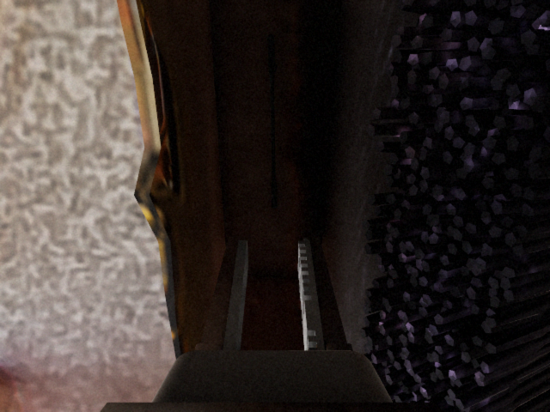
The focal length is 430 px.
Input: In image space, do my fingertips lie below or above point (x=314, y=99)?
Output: Below
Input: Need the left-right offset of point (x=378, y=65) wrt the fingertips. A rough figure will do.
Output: 0.04m to the right
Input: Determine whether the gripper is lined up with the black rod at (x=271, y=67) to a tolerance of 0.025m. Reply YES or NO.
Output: NO
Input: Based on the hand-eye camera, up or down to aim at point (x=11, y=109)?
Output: Up
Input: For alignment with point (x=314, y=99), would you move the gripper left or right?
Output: Right
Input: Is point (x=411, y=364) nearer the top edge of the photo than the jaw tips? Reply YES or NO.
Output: NO
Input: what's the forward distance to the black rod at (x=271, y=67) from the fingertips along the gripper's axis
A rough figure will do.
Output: 0.15m
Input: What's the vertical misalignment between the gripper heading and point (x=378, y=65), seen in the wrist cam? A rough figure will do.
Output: 0.06m up
